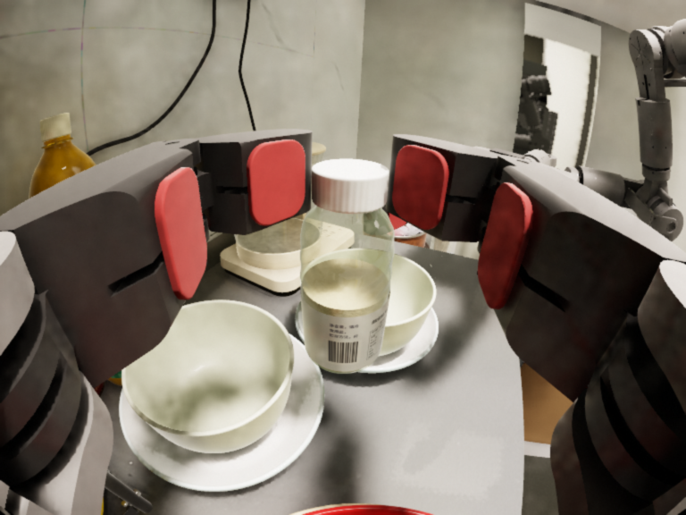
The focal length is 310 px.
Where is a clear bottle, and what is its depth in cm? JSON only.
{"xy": [335, 327], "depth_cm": 16.1}
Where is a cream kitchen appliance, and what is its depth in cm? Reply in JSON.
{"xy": [286, 282], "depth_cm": 42.0}
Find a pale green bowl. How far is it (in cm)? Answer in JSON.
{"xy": [224, 406], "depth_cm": 25.1}
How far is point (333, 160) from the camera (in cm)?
15.3
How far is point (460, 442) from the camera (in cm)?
24.1
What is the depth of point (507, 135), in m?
0.88
